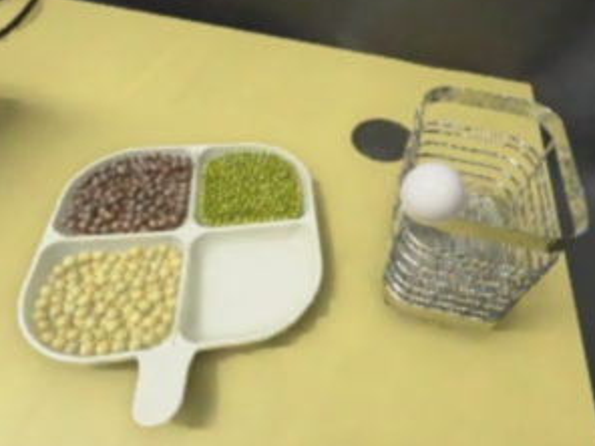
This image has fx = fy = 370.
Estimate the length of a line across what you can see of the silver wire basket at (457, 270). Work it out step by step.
True span ≈ 13.9 cm
Opposite edges: (468, 329), (512, 97)
Span in pixels = √((512 - 468)² + (329 - 97)²) = 236 px
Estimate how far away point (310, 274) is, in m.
0.243
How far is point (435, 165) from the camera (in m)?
0.108
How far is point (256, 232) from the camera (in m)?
0.255
